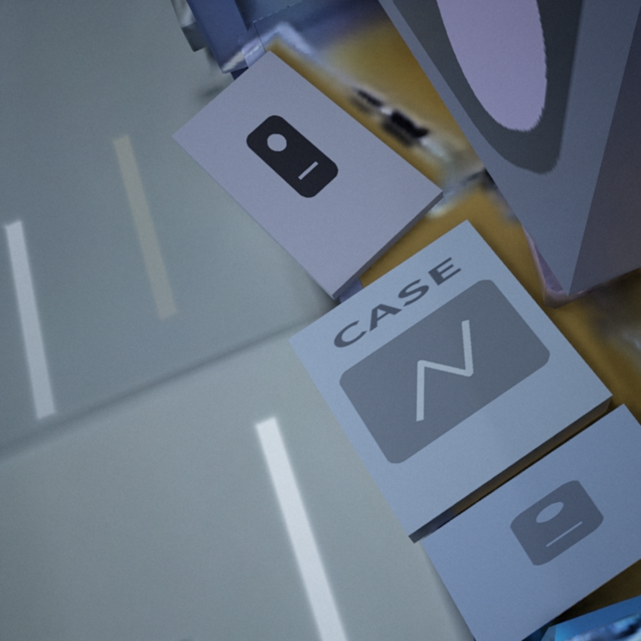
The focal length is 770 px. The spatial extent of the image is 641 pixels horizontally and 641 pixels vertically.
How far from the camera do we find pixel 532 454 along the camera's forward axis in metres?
0.41

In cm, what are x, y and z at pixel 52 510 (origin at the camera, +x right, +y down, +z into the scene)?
(-19.0, 13.5, 54.4)

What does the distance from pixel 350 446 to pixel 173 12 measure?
1.490 feet

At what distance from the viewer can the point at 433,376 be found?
1.401ft

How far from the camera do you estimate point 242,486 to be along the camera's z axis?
20.42 inches

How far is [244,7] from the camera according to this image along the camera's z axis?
2.025ft

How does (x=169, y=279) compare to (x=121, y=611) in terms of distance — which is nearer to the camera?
(x=121, y=611)

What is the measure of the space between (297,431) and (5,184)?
0.36 metres

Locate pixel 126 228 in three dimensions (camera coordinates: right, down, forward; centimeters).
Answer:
(-16.0, -7.6, 62.9)

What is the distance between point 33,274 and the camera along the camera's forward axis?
63.3 centimetres

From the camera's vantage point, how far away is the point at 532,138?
0.20 meters

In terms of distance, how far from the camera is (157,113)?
2.206ft

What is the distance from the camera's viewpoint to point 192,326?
578 mm

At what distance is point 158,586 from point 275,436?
124mm

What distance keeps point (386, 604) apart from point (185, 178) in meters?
0.37

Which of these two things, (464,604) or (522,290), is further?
(522,290)

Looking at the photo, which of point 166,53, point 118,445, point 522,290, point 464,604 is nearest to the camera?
point 464,604

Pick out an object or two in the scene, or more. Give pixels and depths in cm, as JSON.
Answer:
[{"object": "flat lilac-white box", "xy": [263, 155], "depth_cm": 54.2}, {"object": "flat blue-grey box", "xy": [563, 554], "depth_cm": 37.6}]
